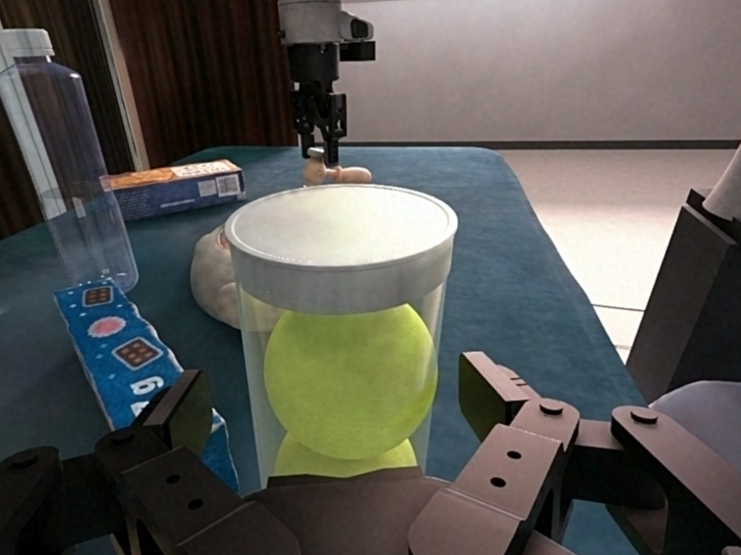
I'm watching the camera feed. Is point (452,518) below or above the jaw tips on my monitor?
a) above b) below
b

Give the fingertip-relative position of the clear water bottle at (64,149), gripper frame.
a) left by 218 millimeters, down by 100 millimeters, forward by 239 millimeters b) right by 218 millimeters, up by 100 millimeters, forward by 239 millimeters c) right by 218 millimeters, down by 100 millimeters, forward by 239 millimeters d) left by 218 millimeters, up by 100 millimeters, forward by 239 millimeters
d

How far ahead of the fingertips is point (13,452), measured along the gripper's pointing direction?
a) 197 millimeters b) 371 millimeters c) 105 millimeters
c

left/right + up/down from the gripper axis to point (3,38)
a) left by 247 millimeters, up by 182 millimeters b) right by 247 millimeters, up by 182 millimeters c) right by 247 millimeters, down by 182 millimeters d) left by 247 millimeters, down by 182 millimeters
a

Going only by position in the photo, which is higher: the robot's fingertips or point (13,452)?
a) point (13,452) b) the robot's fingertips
b

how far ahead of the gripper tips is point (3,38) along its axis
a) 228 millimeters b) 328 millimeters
a

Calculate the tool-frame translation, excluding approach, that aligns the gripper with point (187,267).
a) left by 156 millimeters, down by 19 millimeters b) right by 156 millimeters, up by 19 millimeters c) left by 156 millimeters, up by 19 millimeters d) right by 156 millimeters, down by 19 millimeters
a

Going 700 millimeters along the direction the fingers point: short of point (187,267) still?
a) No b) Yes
a

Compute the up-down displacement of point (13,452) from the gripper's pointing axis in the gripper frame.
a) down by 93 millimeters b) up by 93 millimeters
a

